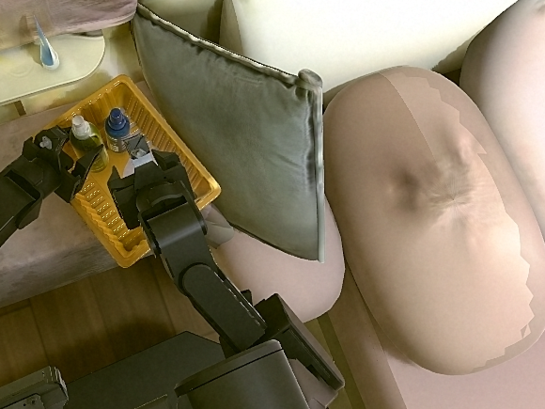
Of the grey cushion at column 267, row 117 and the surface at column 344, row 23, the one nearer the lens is the grey cushion at column 267, row 117.
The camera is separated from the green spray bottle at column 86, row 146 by 1.3 m.
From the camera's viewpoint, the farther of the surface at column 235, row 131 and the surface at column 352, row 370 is the surface at column 352, row 370.
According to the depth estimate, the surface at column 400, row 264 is 1.5 m from the camera.
